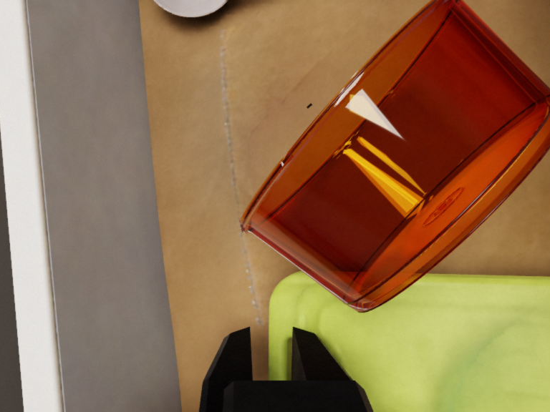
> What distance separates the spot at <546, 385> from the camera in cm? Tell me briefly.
About 15.4 cm from the camera.
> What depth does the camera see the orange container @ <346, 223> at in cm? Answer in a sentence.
It's roughly 10.9 cm from the lens.
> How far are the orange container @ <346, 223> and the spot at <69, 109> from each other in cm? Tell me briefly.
Just about 10.5 cm.
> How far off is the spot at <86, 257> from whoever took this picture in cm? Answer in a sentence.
It's 15.6 cm away.
